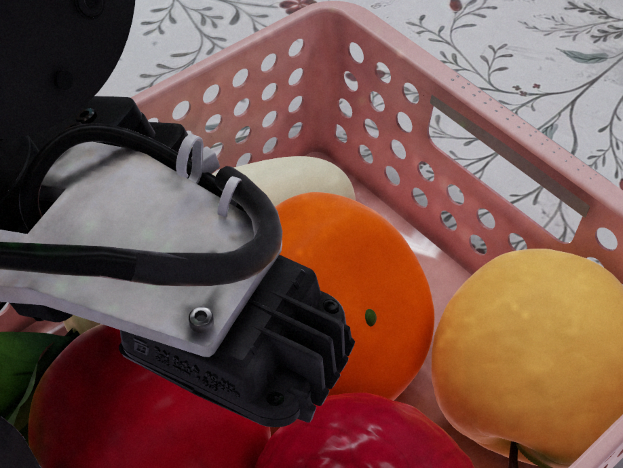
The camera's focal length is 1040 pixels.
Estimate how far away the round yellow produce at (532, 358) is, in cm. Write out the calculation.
Actual size ≈ 7.6 cm
Endpoints: (459, 431), (615, 277)
Size in pixels = sqrt((615 - 459)^2 + (431 - 277)^2) = 219 px
Distance = focal length * actual size / size in pixels = 1040 * 7.6 / 219 = 36.1 cm
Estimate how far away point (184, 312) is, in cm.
23.6
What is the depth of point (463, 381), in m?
0.348
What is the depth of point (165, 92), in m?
0.390
